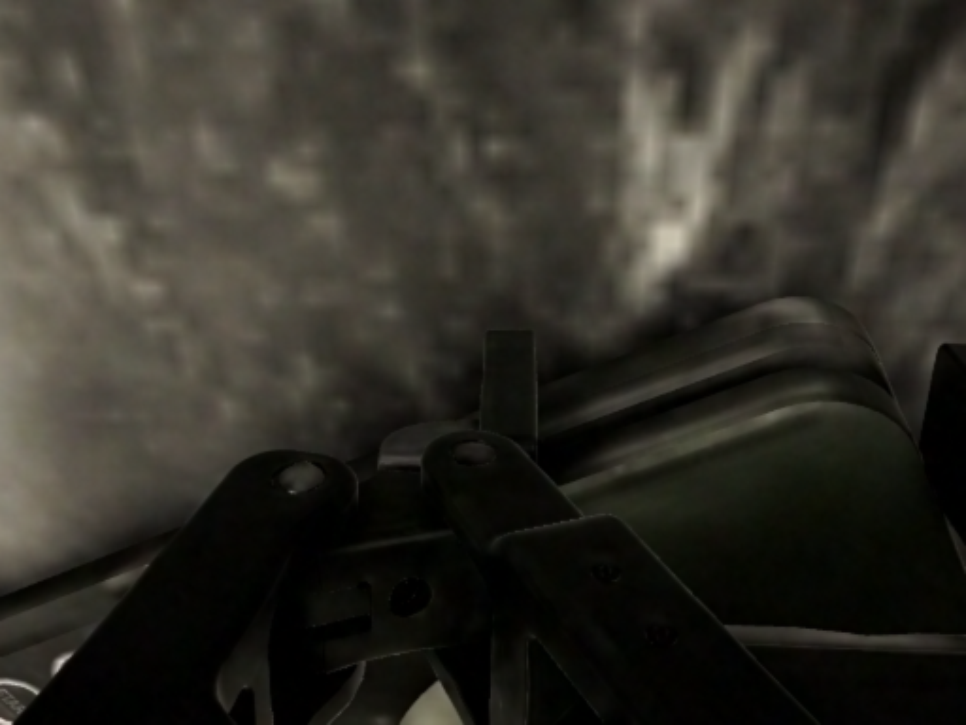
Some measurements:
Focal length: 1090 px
the spot at column 49, row 648 offset from fingertips along pointing direction	10 mm
TCP to the spot at column 117, row 588 along tool axis	8 mm
fingertip advance needed to reach the spot at column 53, row 610	9 mm
gripper-frame up/down to the spot at column 49, row 648	down by 63 mm
